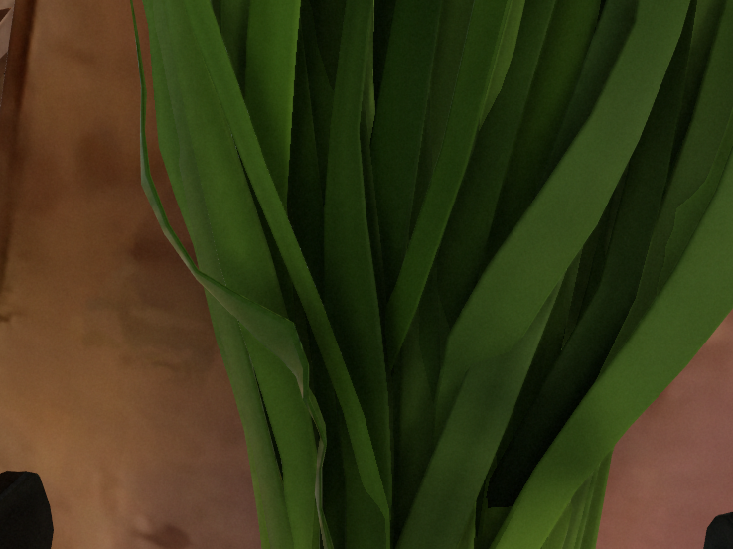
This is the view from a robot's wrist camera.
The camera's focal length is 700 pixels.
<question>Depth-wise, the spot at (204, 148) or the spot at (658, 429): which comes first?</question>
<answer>the spot at (204, 148)</answer>
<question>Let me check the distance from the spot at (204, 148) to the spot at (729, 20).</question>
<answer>8.8 centimeters</answer>
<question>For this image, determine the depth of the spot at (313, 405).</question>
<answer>11.5 centimeters</answer>
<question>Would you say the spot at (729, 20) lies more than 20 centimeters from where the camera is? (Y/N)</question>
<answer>N</answer>
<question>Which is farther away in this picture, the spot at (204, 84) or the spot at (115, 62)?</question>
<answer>the spot at (115, 62)</answer>
